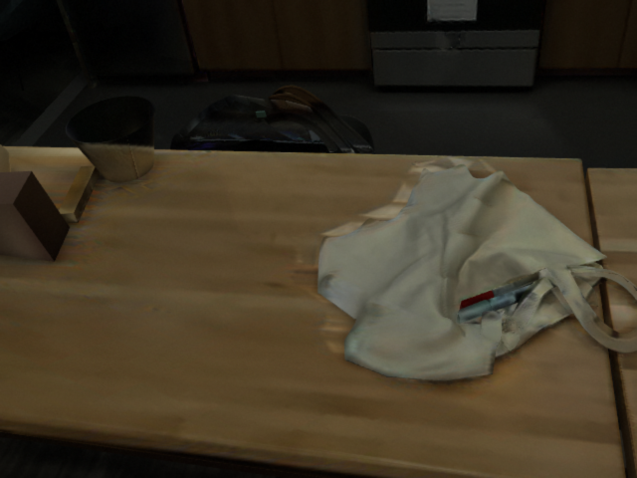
As for the long flat box at (77, 195) and the marker at (508, 300), the farther away is the long flat box.
Of the round tapered container at (111, 137) and the white cloth bag at (401, 331), the camera is closer to the white cloth bag.
In camera coordinates, the spot at (517, 445) has a depth of 752 mm.
The distance between the camera and the spot at (19, 188) comes out to 1054 mm.
The spot at (33, 349) lies at roughly 955 mm from the camera.
In this photo, of the spot at (78, 205) and the spot at (111, 301), the more distant one is the spot at (78, 205).
The spot at (243, 454) is at a depth of 803 mm.
